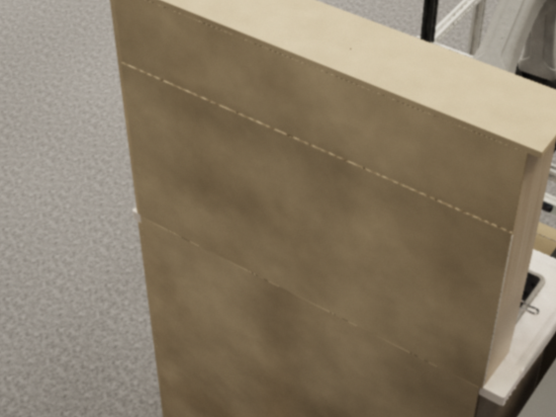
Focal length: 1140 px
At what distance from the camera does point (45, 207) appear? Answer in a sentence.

It's about 2.76 m away.

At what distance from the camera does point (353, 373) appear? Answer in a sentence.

It's about 1.72 m away.

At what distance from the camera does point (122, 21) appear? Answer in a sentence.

It's about 1.55 m away.

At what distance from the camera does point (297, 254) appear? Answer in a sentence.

It's about 1.63 m away.

